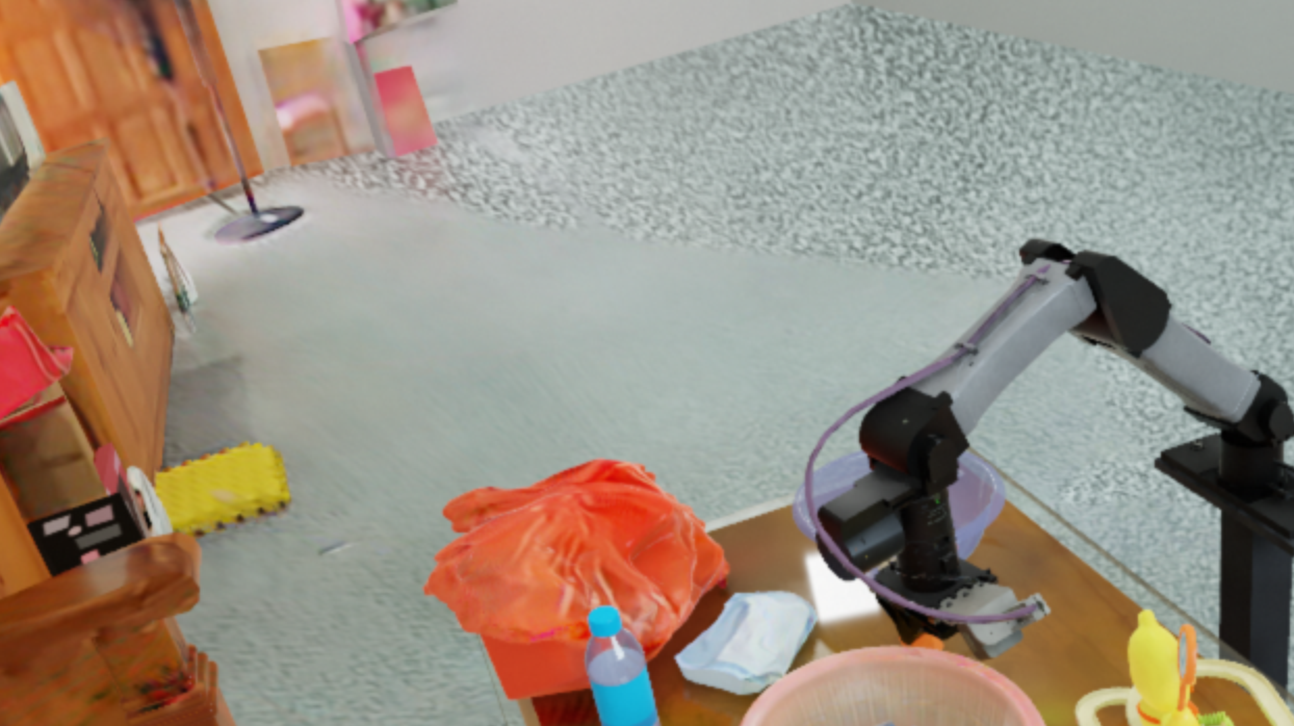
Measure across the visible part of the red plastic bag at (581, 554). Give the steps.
True size ≈ 24.2 cm
Edges: (480, 635), (662, 491)
Size in pixels = sqrt((662 - 480)^2 + (635 - 491)^2) = 232 px
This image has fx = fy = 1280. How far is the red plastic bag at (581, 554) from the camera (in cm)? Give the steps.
Depth = focal length * true size / size in pixels = 1280 * 24.2 / 232 = 133.5 cm
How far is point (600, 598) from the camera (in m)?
1.297
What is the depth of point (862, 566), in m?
1.149
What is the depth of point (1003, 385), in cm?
116.5
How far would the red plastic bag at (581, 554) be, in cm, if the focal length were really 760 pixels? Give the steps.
Depth = focal length * true size / size in pixels = 760 * 24.2 / 232 = 79.3 cm
